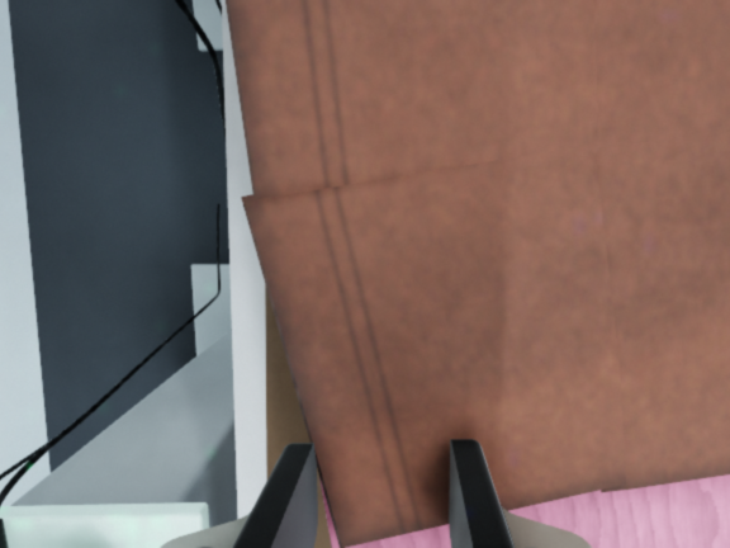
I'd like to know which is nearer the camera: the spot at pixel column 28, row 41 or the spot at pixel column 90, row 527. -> the spot at pixel column 90, row 527
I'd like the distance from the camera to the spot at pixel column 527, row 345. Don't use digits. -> ninety-eight millimetres
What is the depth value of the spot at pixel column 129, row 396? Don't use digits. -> one thousand one millimetres
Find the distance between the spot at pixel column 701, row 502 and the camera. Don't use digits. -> one hundred six millimetres
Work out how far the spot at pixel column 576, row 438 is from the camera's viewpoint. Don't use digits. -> one hundred one millimetres
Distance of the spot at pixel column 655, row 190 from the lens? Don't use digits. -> ninety-one millimetres
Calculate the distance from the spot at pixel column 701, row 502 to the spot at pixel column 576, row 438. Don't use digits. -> thirty-seven millimetres
